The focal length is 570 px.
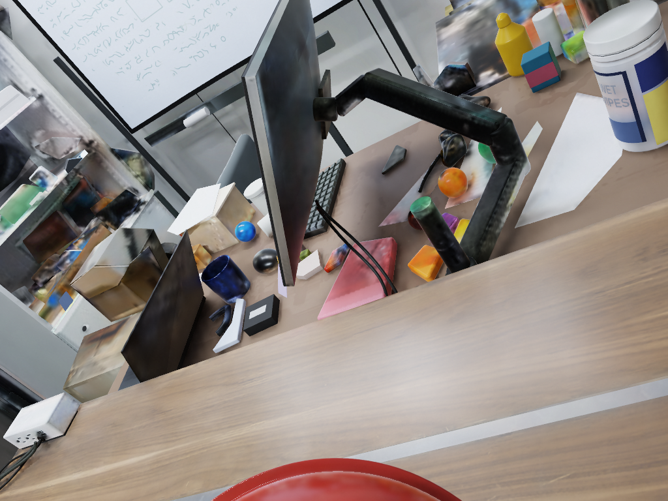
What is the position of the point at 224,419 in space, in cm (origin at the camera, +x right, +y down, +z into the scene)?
(-16.5, 25.4, 86.3)

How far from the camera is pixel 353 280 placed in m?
1.10

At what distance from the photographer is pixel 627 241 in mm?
677

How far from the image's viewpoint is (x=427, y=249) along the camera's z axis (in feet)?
3.44

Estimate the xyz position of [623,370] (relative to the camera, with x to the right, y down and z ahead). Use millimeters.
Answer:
(285, 118, 566)

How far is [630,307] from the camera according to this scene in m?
0.61

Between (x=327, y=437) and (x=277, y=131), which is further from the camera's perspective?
(x=277, y=131)

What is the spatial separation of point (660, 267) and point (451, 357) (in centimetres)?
25.2

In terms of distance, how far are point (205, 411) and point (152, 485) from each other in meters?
0.13

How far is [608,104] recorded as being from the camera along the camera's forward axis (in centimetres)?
93.0

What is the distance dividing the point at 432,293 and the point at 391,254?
1.003 ft

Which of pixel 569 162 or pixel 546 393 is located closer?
pixel 546 393

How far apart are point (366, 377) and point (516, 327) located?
0.20 metres

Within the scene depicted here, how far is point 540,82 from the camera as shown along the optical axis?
125.0 cm

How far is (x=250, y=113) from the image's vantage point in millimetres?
789

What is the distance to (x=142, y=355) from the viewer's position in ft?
3.62

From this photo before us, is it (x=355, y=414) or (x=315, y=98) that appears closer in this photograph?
(x=355, y=414)

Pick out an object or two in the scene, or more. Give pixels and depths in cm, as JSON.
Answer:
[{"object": "orange ball", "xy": [453, 181], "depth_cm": 112.5}, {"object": "blue box", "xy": [537, 61], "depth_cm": 122.2}, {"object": "laptop", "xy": [162, 354], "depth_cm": 118.7}]
